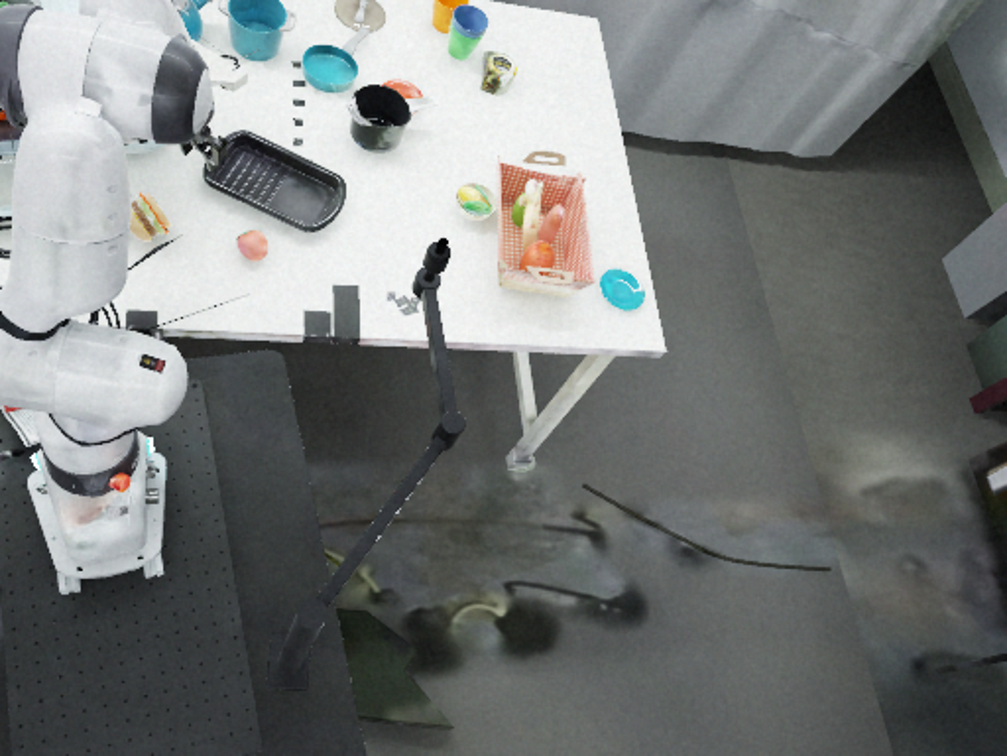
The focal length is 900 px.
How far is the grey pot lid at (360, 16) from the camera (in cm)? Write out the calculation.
True span ≈ 10.5 cm
Endpoints: (336, 16), (385, 16)
Span in the image = 385 - 336 = 49 px
Distance = focal length × true span / span in the image = 900 × 10.5 / 49 = 192.9 cm
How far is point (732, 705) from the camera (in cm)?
232.7
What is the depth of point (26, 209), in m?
0.875
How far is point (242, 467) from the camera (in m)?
1.436
